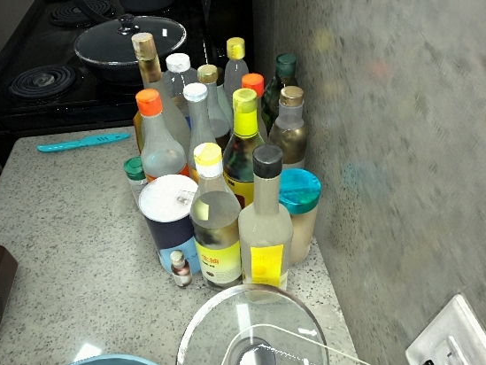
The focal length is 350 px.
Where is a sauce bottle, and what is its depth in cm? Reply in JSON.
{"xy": [211, 203], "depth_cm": 41.0}
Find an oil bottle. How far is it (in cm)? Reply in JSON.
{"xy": [263, 236], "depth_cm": 40.8}
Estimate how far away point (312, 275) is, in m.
0.560
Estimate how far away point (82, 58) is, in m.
0.788
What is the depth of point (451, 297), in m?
0.259
